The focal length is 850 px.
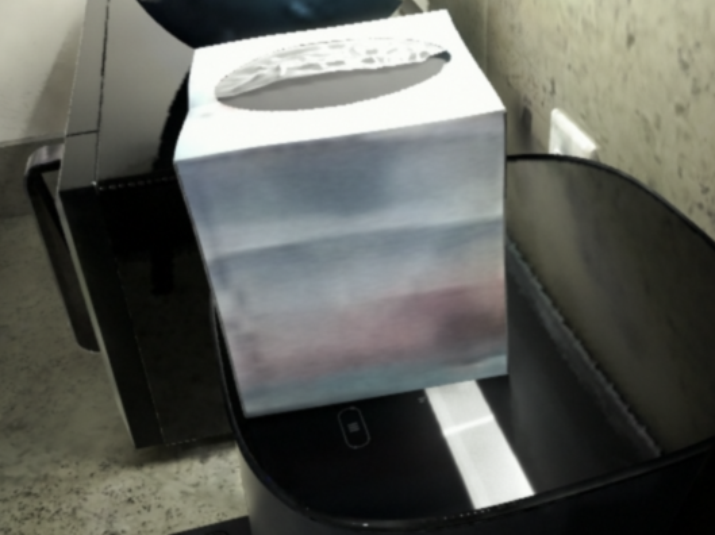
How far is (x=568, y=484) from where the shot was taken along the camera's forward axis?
32.6cm

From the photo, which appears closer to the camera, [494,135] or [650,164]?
[494,135]

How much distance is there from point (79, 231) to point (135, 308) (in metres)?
0.078

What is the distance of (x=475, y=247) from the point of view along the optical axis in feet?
1.103

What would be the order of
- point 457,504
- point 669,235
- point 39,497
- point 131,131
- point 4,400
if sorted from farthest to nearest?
point 4,400 → point 39,497 → point 131,131 → point 669,235 → point 457,504

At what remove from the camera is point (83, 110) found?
690 millimetres

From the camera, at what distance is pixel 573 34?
2.009 ft

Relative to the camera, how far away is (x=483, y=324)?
0.360m

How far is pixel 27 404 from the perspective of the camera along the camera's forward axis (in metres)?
0.817

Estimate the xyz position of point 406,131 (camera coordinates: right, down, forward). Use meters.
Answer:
(0.017, -0.049, 0.303)

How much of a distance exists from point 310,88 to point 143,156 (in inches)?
11.84

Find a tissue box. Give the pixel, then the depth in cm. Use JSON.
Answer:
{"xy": [306, 176], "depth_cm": 30.9}

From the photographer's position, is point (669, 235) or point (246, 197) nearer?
point (246, 197)

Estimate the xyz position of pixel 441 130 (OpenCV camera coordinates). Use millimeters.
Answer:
(30, -49, 305)

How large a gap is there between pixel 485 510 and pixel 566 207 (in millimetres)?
214

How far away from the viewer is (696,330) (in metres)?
0.385

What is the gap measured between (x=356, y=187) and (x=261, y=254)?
46mm

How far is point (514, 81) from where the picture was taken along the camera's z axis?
0.745 metres
